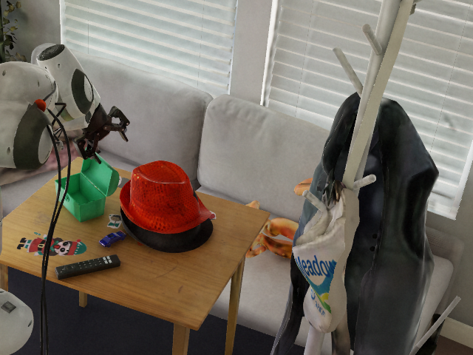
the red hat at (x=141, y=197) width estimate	0.17 m
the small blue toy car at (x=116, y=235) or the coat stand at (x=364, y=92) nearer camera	the coat stand
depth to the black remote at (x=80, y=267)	1.71 m
